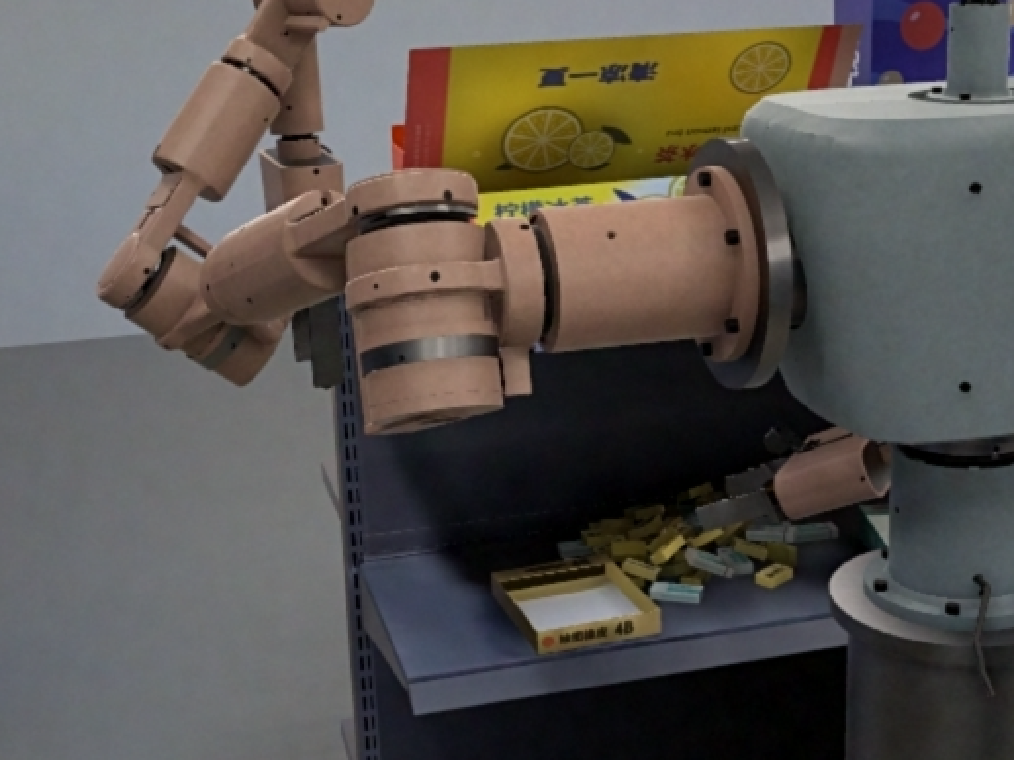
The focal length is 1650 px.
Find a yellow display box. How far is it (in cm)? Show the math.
Location: (547, 598)
Endpoints: (508, 614), (643, 592)
Size in the image = √((643 - 508)² + (614 - 592)²) = 137 px
Real size ≈ 13.8 cm
Depth = focal length · real size / size in the image = 1650 · 13.8 / 137 = 166.2 cm
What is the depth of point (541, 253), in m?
1.043
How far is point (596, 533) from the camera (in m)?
1.819
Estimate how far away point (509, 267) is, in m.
1.021
